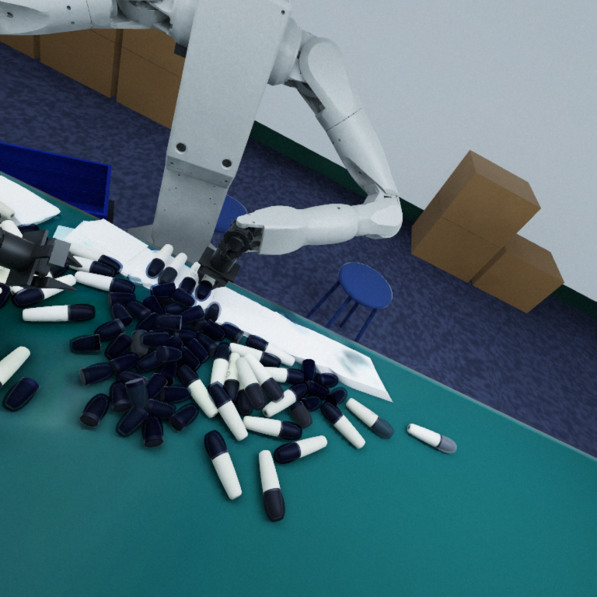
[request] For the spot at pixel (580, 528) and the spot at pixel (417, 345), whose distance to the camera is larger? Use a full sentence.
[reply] Between the spot at pixel (580, 528) and the spot at pixel (417, 345), the greater distance from the camera belongs to the spot at pixel (417, 345).
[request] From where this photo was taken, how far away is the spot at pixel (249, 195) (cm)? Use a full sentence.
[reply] The depth at the spot at pixel (249, 195) is 298.0 cm.
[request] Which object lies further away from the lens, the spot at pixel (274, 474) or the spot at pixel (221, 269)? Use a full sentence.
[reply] Of the two, the spot at pixel (274, 474) and the spot at pixel (221, 269), the farther is the spot at pixel (221, 269).
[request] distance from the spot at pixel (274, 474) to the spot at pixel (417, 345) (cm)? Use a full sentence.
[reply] Going straight from the spot at pixel (274, 474) to the spot at pixel (417, 345) covers 193.1 cm.
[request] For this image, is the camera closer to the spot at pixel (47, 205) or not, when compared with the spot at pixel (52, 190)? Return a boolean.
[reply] True
